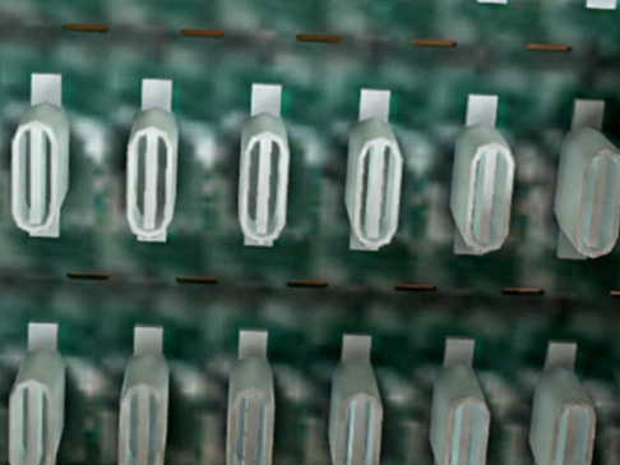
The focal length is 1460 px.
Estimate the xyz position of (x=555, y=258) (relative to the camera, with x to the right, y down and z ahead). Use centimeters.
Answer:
(1.8, 0.2, 10.6)

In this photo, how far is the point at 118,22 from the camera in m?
0.099

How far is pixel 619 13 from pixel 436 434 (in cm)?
3.3

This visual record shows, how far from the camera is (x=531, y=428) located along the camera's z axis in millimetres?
109

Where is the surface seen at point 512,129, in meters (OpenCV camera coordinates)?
(0.014, -0.007, 0.102)

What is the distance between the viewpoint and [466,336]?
10.7 centimetres

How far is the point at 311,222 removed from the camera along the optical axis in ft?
0.341

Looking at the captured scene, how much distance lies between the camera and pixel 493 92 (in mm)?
102

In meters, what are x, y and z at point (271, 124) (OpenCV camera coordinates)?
(-0.003, -0.007, 0.097)

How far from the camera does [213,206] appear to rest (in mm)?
103

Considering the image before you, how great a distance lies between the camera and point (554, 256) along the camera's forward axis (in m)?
0.105

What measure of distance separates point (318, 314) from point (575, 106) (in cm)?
2.4

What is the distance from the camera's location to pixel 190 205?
0.338ft

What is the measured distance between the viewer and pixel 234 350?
106mm
